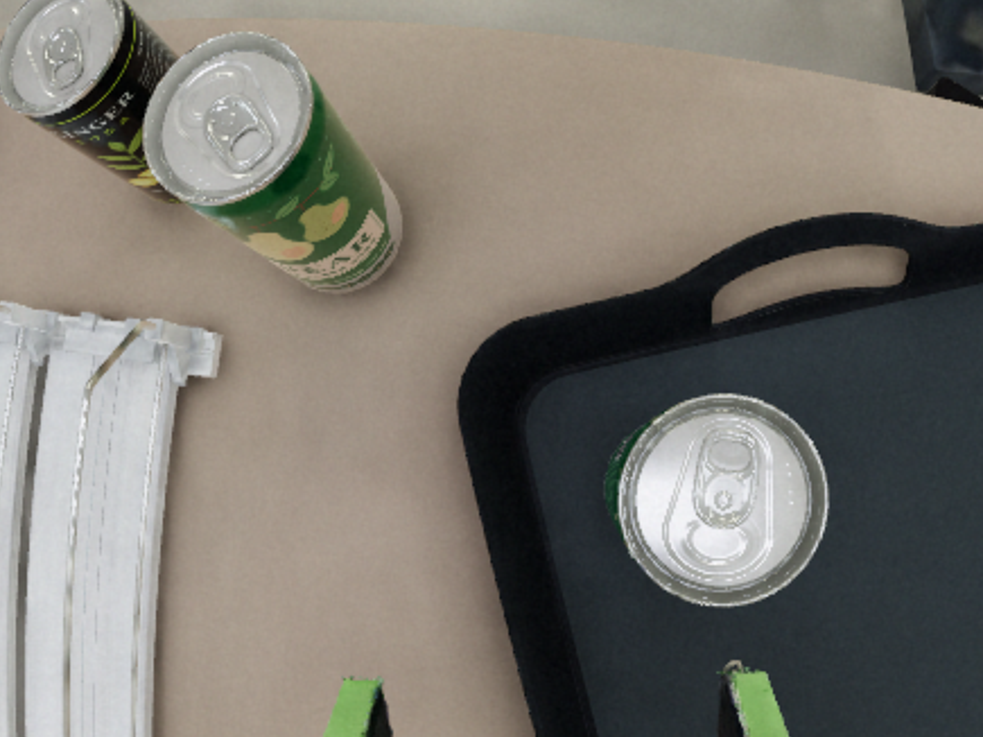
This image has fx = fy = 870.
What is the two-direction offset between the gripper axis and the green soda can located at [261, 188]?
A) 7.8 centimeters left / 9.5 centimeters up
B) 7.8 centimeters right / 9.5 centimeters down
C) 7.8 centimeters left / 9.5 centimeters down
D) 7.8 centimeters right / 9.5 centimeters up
A
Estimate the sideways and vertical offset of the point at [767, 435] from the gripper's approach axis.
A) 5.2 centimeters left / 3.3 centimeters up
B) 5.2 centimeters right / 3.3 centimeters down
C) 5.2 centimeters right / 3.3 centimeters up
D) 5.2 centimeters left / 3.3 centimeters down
C
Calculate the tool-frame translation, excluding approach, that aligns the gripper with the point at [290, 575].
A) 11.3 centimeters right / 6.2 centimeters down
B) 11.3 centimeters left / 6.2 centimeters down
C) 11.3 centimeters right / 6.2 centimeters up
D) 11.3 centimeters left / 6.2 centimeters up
B
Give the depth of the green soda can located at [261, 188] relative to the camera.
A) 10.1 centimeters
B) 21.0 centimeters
B
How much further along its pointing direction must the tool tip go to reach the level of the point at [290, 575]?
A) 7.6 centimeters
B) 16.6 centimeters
B
